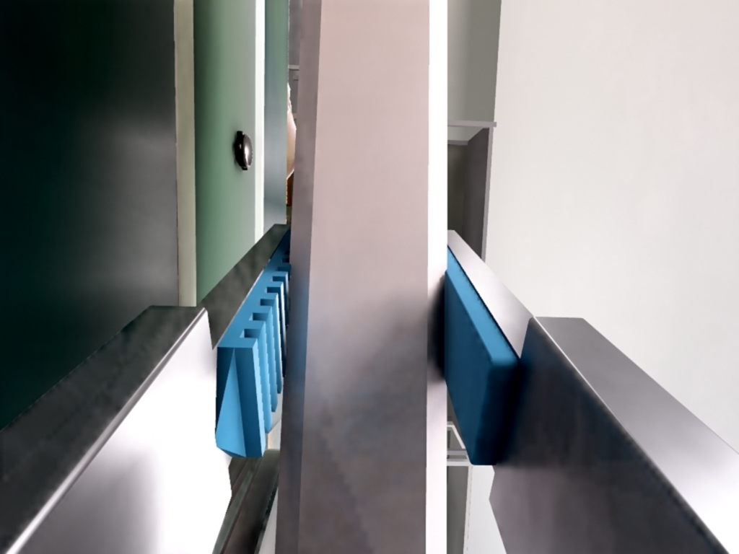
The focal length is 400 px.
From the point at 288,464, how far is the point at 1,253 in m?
0.206

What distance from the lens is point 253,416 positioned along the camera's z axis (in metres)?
0.047

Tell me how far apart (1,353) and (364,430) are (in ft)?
0.705

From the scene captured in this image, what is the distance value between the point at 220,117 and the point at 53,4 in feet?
0.907

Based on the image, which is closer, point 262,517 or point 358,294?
point 358,294

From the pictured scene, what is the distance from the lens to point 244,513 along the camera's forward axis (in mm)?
313

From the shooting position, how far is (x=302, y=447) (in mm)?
59

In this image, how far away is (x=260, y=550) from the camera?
261 millimetres

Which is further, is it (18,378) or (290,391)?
(18,378)

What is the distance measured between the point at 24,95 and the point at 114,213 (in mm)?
88

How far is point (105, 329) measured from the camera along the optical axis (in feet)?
0.870

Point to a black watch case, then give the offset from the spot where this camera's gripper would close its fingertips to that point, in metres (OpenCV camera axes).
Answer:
(242, 156), offset (-0.171, -0.161, 0.447)

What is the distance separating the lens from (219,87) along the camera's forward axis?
47.8 centimetres

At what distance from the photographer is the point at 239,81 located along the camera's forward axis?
557mm

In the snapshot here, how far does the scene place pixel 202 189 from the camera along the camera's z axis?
43.5 cm

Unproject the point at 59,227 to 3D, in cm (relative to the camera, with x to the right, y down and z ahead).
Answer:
(-17.3, -2.8, 22.1)

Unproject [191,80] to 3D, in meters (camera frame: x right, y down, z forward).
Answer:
(-0.172, -0.190, 0.384)

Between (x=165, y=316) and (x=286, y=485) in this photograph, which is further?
(x=286, y=485)
